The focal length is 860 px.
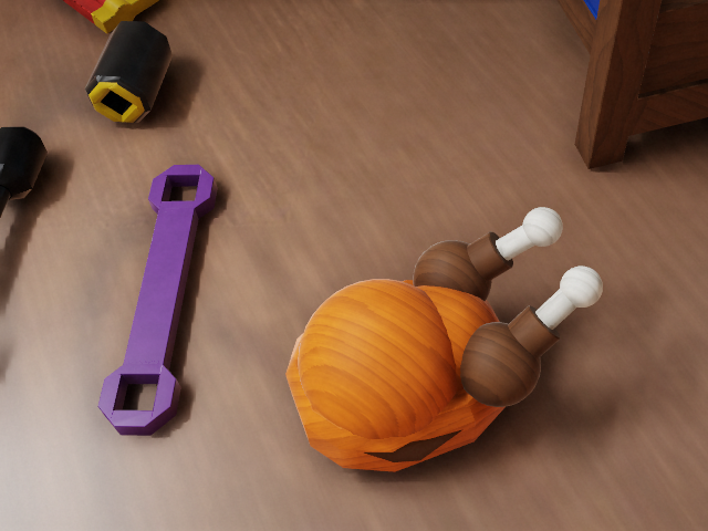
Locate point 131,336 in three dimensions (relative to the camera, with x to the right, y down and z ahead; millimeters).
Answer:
(-65, 21, 252)

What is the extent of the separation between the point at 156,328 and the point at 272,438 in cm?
4.9

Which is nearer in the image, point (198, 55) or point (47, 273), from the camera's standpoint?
point (47, 273)

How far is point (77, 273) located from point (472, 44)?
165mm

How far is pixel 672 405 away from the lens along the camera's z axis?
23.2 centimetres

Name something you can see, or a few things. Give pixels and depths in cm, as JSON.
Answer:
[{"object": "purple bar", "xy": [148, 368], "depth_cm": 24.6}, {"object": "rounded orange toy", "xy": [397, 368], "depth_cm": 20.1}, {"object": "black cylinder", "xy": [144, 63], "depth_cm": 30.5}]

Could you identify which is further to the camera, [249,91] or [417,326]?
[249,91]

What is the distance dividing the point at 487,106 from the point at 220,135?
0.095 metres

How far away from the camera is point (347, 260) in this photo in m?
0.270

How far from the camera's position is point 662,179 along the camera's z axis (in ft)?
0.912

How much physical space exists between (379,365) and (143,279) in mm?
97

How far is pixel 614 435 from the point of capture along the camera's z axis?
22.9 cm

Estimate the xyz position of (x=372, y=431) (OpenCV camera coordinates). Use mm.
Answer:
(4, 40, 207)

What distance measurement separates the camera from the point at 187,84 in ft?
1.063

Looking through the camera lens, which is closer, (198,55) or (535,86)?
(535,86)

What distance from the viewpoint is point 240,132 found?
0.307 metres

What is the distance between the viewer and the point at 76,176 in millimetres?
301

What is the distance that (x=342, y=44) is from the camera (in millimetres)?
330
